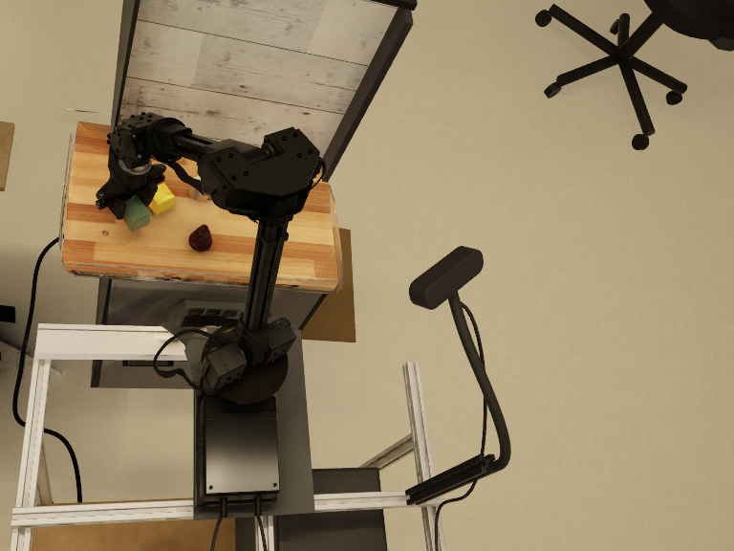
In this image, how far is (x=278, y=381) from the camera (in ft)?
2.70

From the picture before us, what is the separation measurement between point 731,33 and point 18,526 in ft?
7.33

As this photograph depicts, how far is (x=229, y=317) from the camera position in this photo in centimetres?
111.0

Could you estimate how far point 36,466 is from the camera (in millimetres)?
801

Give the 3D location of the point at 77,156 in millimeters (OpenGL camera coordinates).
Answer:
(-425, 175, -998)

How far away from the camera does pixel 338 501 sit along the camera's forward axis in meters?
0.90

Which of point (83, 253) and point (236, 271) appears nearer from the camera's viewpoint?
point (83, 253)

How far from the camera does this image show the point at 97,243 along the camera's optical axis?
947mm

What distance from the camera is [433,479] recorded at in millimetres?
855

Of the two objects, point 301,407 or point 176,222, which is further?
point 176,222

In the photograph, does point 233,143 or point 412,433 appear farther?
point 412,433

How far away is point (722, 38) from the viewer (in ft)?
6.78

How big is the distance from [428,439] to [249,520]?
0.33m

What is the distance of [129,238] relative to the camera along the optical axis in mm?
968

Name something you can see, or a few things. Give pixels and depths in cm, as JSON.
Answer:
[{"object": "brown toy tree", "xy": [202, 235], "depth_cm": 97.0}, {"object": "green arch block", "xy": [140, 214], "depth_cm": 92.7}]

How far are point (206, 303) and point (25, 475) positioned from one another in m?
0.37

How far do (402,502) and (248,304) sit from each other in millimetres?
383

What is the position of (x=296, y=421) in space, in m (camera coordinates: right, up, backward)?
(-0.094, -0.194, -0.904)
